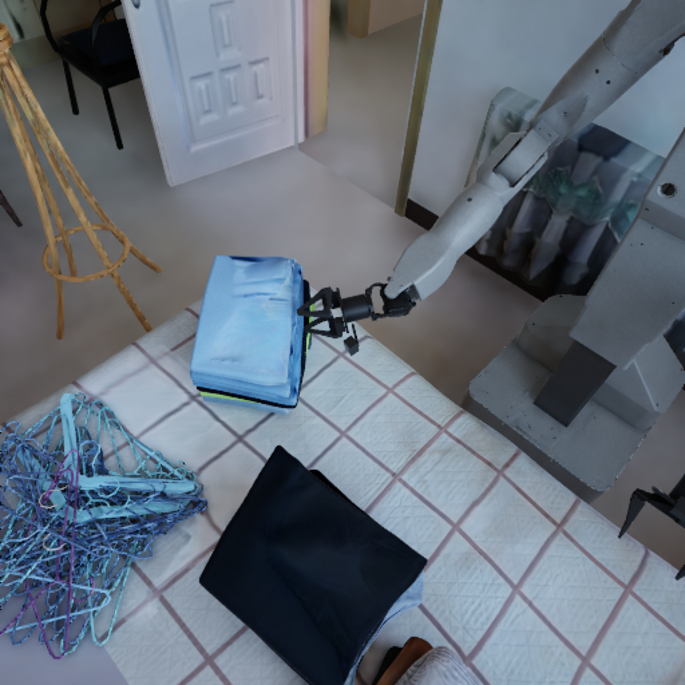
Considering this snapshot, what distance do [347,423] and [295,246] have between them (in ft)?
4.35

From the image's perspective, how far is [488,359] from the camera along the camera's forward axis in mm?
2052

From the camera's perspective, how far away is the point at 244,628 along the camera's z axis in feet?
3.24

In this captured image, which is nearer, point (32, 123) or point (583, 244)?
point (32, 123)

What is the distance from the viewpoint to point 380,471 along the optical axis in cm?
119.3

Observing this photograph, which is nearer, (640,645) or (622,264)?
(640,645)

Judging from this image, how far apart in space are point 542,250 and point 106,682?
181.3 cm

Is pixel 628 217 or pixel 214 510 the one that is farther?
pixel 628 217

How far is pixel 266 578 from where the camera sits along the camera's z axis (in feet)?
2.70

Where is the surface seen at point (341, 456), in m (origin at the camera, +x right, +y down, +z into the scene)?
(-0.002, 0.269, 1.213)

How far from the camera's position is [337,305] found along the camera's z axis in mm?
1172

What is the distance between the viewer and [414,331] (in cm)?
212.3

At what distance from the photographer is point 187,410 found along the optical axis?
49.86 inches

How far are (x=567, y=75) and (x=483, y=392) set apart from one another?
93.6 cm

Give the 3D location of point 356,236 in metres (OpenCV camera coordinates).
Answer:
(0.067, -0.509, 2.467)

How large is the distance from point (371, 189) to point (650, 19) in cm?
187.2

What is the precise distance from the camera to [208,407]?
1275 millimetres
